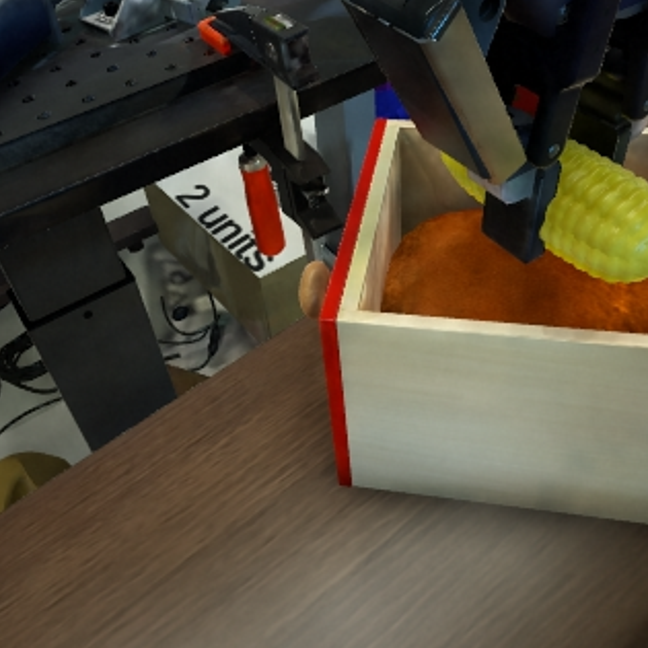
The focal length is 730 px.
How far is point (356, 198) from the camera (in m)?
0.255
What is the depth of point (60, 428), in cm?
118.6
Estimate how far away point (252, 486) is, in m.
0.278
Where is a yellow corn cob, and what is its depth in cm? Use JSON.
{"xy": [636, 245], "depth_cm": 20.2}
